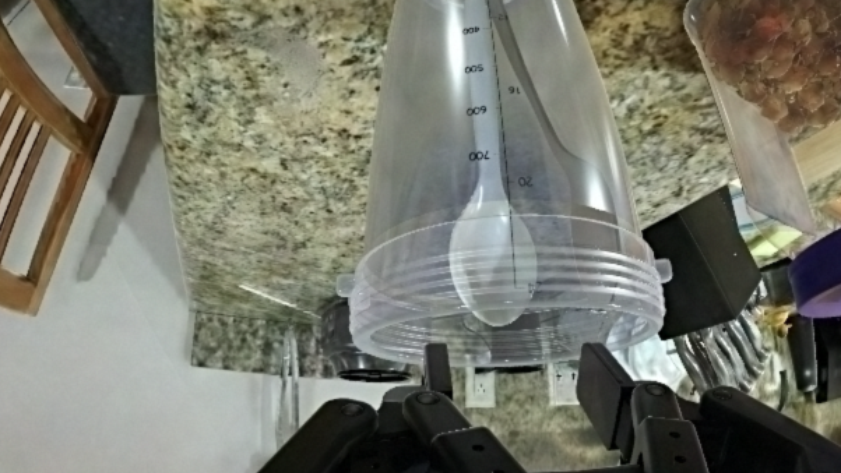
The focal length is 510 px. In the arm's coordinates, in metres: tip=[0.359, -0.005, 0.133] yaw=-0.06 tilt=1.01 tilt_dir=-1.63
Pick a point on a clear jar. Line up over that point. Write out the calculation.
Clear jar: pixel (808, 84)
Spot straight below the gripper: (497, 133)
Error right in the picture ≈ 0.127 m
Error up in the picture ≈ 0.052 m
Picture right, in the arm's axes = (cos(yaw), sin(yaw)) = (cos(-0.06), sin(-0.06)) = (0.998, -0.060)
Picture up, in the arm's axes = (-sin(yaw), cos(yaw)) = (0.060, 0.998)
Move = error right * picture right + error up * picture up = 0.127 * (0.998, -0.060) + 0.052 * (0.060, 0.998) = (0.130, 0.044) m
New position = tip + move = (0.359, -0.005) + (0.130, 0.044) = (0.489, 0.039) m
Distance to move = sqrt(0.130^2 + 0.044^2) = 0.137 m
Lined up before moving (within 0.02 m)? 0.137 >= 0.02, so no
